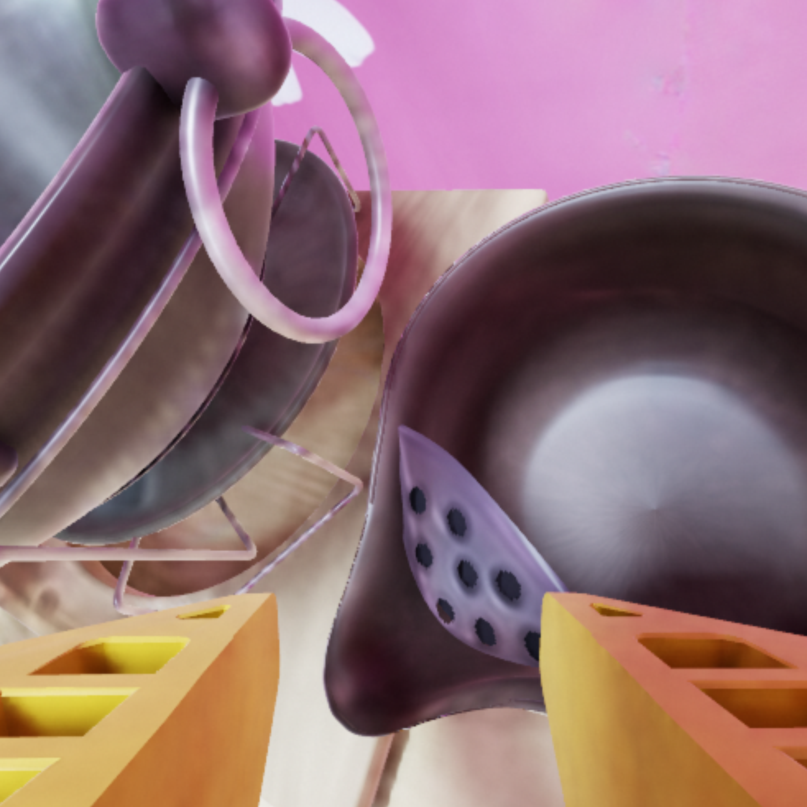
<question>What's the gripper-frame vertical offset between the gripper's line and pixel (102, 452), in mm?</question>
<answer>15 up</answer>
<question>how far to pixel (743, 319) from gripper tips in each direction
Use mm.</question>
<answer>89 to the right, 33 up, 76 forward</answer>
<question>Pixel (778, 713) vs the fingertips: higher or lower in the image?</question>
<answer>lower</answer>
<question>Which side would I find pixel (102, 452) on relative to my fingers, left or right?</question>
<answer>left</answer>
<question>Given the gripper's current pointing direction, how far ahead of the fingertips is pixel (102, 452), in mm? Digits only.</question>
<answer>27</answer>
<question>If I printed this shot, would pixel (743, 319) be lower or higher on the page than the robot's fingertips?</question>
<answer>higher</answer>
